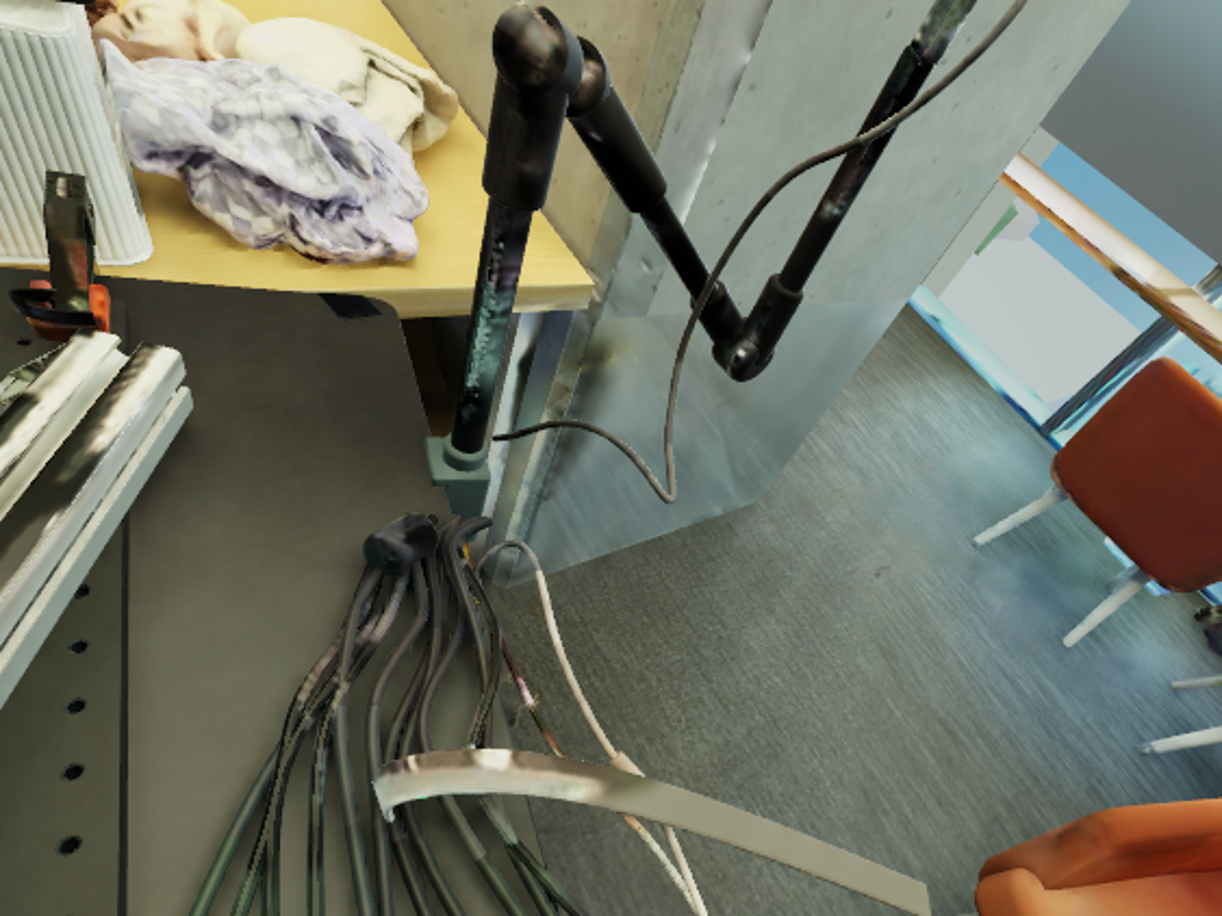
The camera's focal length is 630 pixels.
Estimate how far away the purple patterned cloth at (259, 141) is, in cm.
55.4
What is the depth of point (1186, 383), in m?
1.41
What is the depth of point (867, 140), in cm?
28.2
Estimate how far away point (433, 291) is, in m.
0.64
